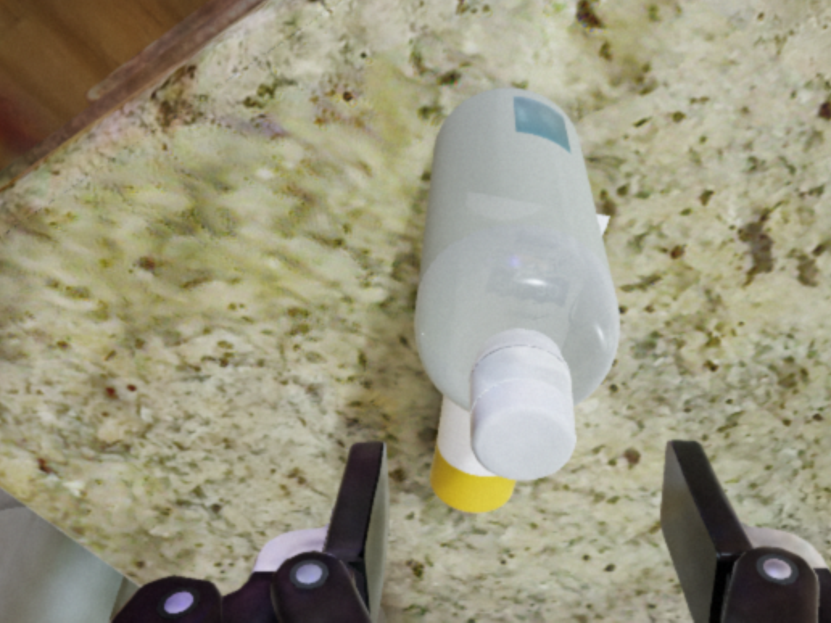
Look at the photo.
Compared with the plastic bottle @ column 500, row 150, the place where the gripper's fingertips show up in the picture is lower.
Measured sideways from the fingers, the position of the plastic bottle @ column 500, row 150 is 0.002 m left.
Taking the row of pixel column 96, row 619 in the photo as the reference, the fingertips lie above it.
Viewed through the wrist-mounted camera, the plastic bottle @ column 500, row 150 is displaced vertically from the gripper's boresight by 0.048 m up.
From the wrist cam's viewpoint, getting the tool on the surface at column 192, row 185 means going up.
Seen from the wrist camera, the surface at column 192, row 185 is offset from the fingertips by 0.127 m left.
